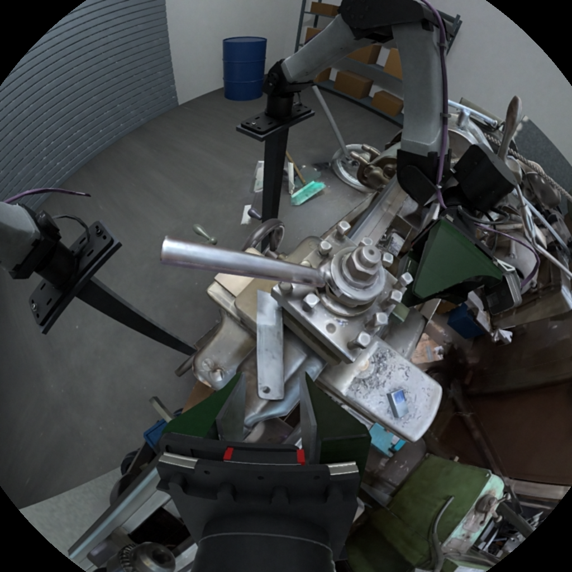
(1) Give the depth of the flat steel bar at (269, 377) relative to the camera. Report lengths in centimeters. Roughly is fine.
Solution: 18 centimeters
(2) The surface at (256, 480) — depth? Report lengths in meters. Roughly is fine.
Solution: 0.07 meters
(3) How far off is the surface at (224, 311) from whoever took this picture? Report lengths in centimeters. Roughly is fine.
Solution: 28 centimeters
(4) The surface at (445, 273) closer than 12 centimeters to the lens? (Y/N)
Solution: N
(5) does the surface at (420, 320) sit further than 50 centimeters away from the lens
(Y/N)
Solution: N
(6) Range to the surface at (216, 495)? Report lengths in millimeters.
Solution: 64 millimeters
